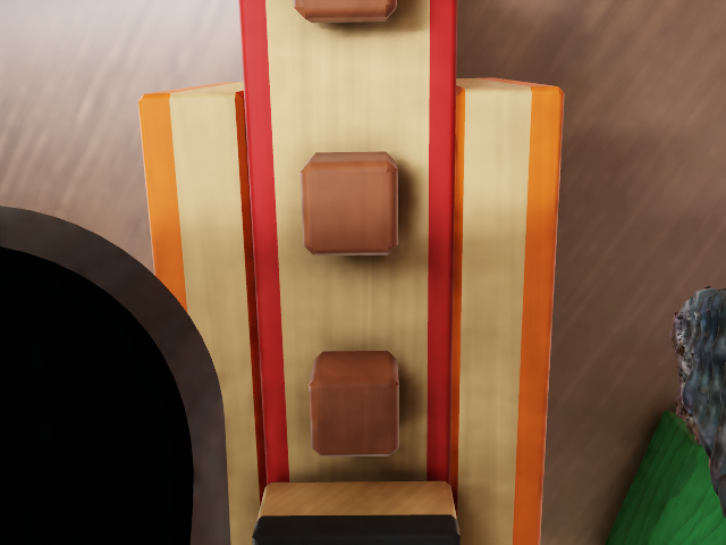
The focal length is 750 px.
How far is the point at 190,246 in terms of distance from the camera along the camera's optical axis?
4.59 inches

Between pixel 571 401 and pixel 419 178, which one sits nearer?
pixel 419 178

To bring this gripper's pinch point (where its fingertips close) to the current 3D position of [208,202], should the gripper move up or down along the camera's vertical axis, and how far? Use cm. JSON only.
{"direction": "up", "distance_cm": 2.2}

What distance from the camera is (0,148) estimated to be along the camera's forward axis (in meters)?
0.209

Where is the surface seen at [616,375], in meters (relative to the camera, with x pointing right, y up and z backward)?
(0.076, -0.031, -0.225)

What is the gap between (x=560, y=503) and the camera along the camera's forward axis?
23.7 cm

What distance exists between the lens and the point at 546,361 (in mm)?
121

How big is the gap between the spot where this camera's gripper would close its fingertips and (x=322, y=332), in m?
0.022

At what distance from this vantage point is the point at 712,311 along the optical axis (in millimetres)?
93

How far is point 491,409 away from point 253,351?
0.040m

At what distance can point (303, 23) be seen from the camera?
10.7cm

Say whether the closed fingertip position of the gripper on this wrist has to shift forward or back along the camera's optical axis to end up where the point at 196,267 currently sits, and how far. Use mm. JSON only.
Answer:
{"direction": "forward", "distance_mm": 19}

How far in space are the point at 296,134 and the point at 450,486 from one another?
2.50 inches

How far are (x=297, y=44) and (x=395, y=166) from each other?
23mm

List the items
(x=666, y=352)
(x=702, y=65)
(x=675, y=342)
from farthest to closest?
1. (x=666, y=352)
2. (x=702, y=65)
3. (x=675, y=342)

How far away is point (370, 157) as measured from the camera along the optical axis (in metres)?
0.106

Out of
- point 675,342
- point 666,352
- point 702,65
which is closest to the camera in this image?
point 675,342

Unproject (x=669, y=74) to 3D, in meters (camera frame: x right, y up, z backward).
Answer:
(0.083, 0.053, -0.201)

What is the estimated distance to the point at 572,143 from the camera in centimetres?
20.7

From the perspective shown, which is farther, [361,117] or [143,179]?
[143,179]

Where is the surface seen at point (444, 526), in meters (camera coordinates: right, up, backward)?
(0.012, -0.039, -0.114)

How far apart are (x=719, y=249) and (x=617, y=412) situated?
5.7cm

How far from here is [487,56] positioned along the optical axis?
0.658 ft

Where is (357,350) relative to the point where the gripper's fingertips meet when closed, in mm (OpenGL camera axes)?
(2, -1, -23)

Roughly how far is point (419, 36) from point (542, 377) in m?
0.057

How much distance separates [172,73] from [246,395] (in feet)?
0.373

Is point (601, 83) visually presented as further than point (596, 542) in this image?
No
